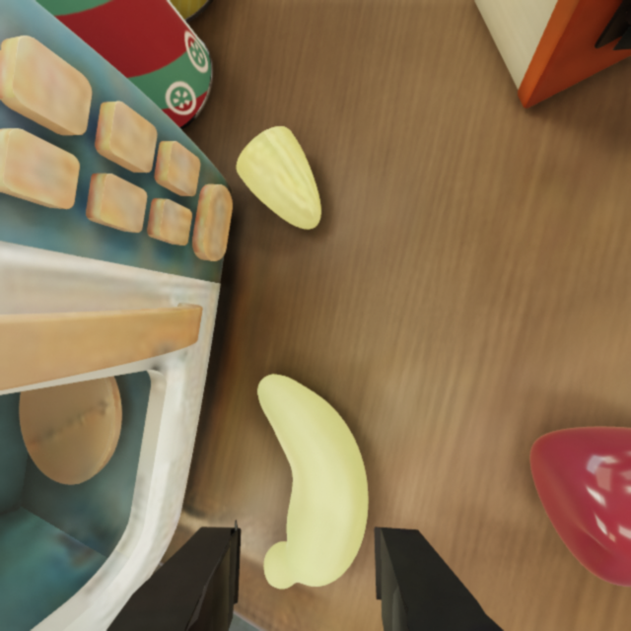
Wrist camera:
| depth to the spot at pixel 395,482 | 13.7 centimeters |
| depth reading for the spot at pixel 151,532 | 14.5 centimeters |
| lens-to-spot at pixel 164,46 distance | 13.9 centimeters |
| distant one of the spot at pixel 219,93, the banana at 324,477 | the spot at pixel 219,93 |
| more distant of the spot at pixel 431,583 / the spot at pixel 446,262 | the spot at pixel 446,262 |
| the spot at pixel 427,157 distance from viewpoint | 13.3 centimeters |
